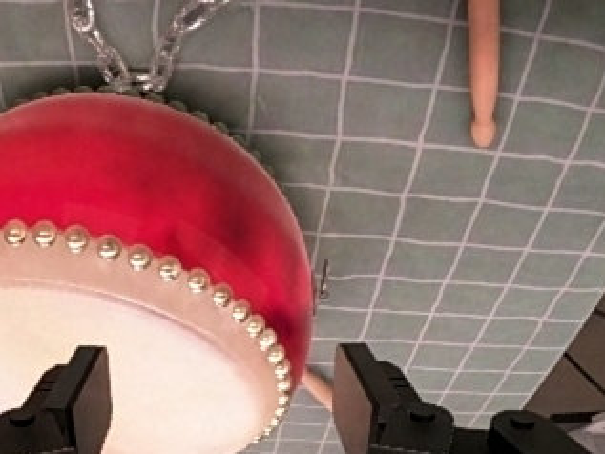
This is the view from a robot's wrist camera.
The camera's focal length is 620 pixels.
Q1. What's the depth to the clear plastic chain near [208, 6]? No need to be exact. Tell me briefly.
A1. Estimated at 11in.

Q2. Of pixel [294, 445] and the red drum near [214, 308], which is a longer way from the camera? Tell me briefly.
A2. It's pixel [294, 445].

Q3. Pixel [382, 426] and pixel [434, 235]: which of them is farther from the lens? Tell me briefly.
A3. Pixel [434, 235].

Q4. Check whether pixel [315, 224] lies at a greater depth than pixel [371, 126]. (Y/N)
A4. Y

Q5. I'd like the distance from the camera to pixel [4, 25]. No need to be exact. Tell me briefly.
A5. It's about 11in away.

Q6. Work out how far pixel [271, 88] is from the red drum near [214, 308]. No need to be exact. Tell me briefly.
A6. approx 5in

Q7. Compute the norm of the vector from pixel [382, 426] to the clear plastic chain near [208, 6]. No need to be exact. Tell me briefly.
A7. Somewhere around 9in.

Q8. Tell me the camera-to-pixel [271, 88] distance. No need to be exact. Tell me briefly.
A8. 13in from the camera.

